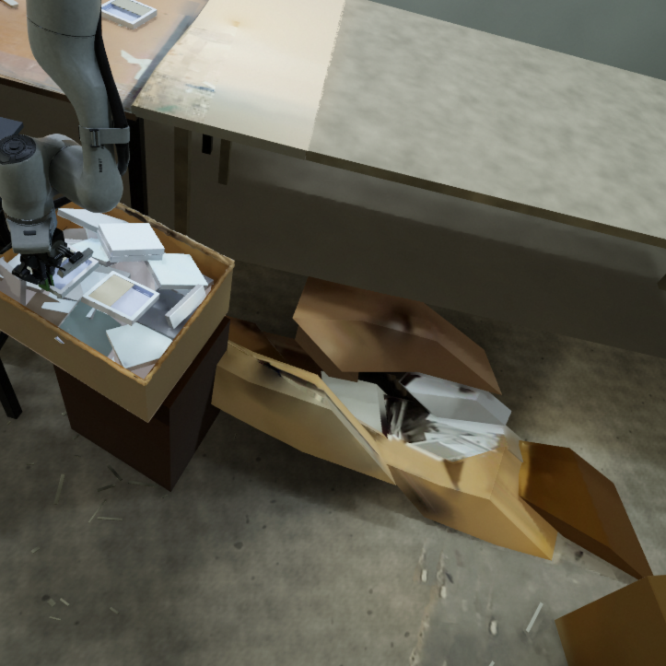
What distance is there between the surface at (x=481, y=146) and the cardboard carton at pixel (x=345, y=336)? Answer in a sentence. As the crow flies, the surface at (x=481, y=146) to the cardboard carton at pixel (x=345, y=336) is 2.1 feet.
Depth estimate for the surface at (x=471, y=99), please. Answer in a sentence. The z-distance from the camera to the surface at (x=471, y=99) is 5.8 feet.
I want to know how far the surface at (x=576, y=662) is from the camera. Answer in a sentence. The distance from the camera to the surface at (x=576, y=662) comes out to 5.4 feet.
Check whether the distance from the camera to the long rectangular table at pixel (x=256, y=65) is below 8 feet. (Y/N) Y.
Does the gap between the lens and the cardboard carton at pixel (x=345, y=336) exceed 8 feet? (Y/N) N.
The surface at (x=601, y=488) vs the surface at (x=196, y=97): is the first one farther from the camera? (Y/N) Y.
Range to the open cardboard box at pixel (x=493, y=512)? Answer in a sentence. The picture puts the open cardboard box at pixel (x=493, y=512) at a depth of 5.9 feet.
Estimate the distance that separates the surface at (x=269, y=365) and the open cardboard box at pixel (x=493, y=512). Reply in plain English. Straight-line distance, the surface at (x=269, y=365) to the open cardboard box at pixel (x=493, y=512): 2.7 feet.
